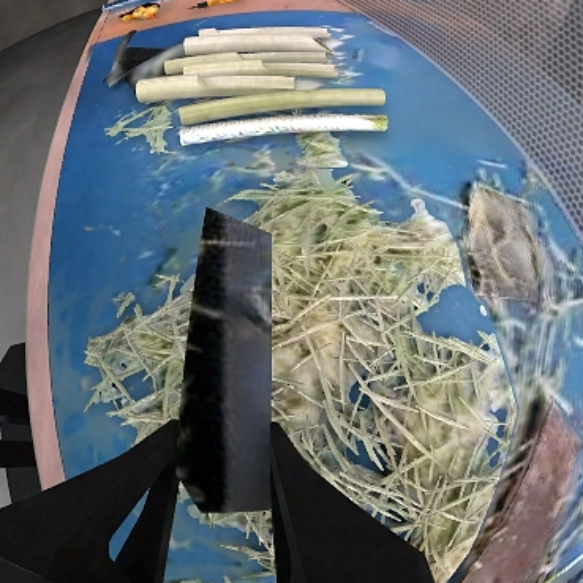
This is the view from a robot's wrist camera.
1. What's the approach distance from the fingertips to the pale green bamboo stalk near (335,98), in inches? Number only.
10.5
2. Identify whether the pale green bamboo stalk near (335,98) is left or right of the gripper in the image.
right
